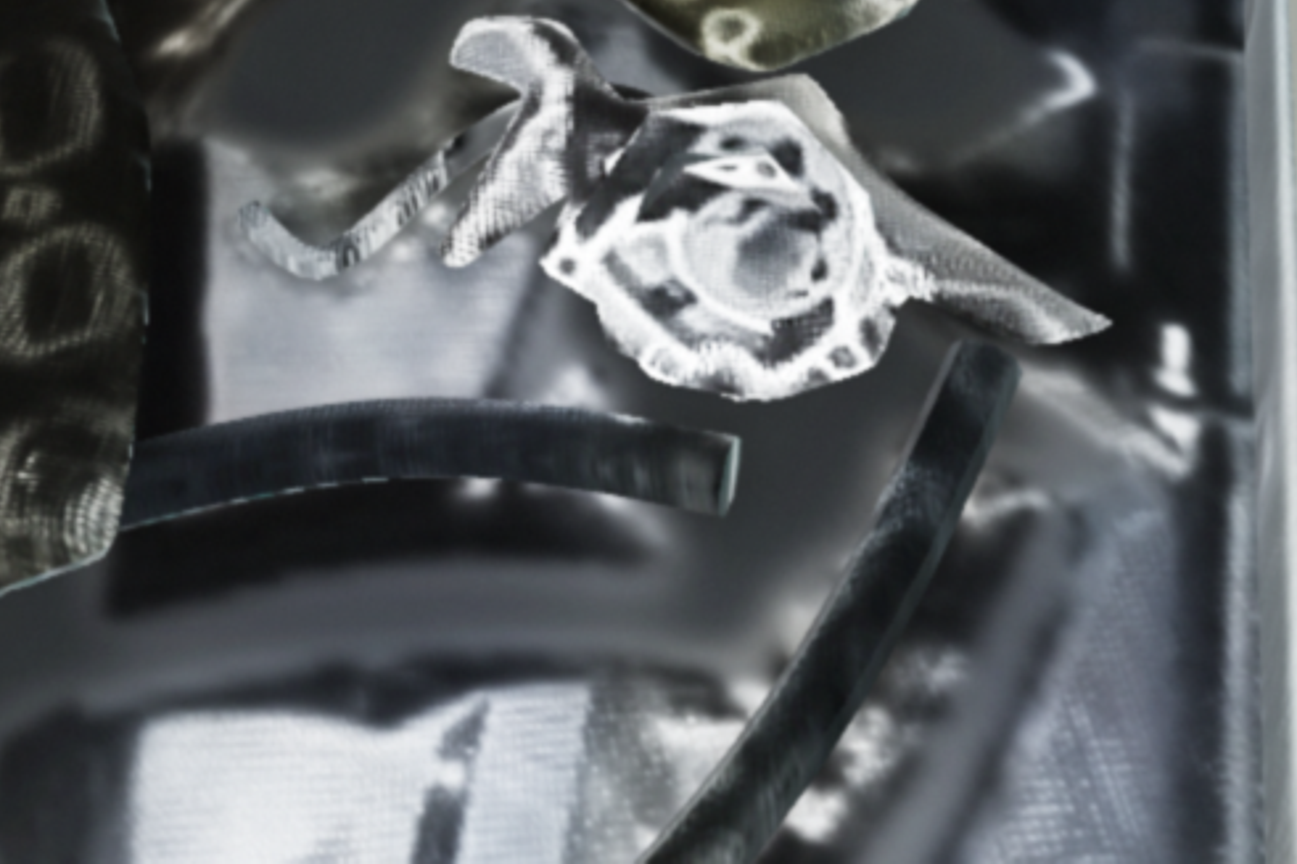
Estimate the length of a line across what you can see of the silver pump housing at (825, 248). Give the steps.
Physical span: about 17.8 cm
Opposite edges: (481, 175), (1072, 301)
Span in the image = sqrt((1072 - 481)^2 + (301 - 175)^2) = 604 px
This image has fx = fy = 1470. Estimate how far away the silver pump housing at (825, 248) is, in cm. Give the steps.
Depth = focal length * physical span / span in the image = 1470 * 17.8 / 604 = 43.3 cm
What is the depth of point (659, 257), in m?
0.426
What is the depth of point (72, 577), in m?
0.418
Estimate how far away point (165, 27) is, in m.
0.497
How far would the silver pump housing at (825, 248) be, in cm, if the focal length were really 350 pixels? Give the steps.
Depth = focal length * physical span / span in the image = 350 * 17.8 / 604 = 10.3 cm
